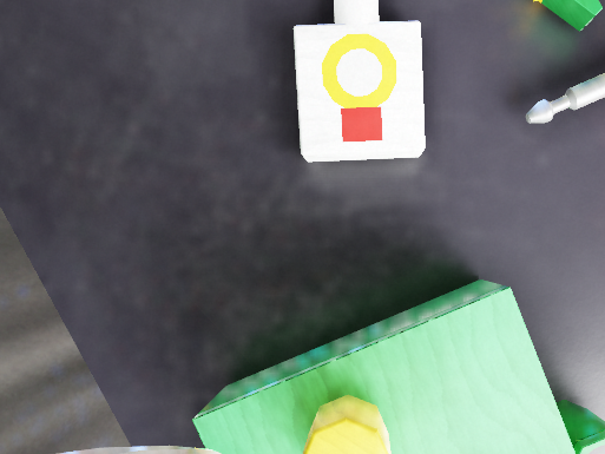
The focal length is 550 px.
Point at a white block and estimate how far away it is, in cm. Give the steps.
Position in the image: (379, 76)
Endpoints: (296, 65), (421, 60)
Apparent size = √((421 - 296)² + (65 - 60)²) = 125 px
Real size ≈ 3.4 cm
Distance from the camera = focal length · real size / apparent size = 550 · 3.4 / 125 = 15.0 cm
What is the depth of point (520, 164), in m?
0.163
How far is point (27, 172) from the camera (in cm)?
16.0
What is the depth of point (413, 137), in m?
0.149
